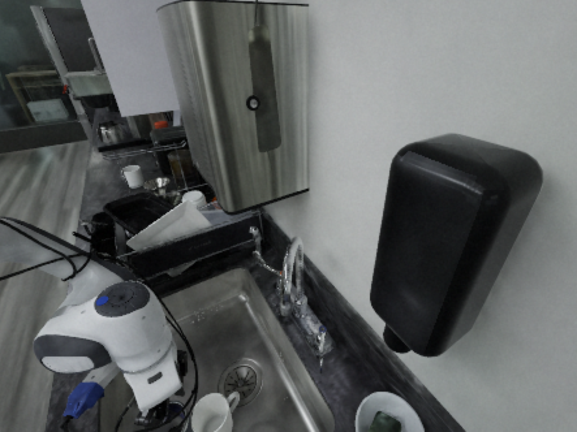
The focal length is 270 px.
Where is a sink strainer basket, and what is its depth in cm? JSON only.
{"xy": [245, 378], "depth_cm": 75.2}
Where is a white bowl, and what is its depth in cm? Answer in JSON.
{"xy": [397, 406], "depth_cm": 52.4}
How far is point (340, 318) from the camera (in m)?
0.663
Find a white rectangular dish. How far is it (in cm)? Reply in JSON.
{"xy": [188, 214], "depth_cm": 75.2}
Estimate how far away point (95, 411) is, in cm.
54.9
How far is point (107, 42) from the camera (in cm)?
65.5
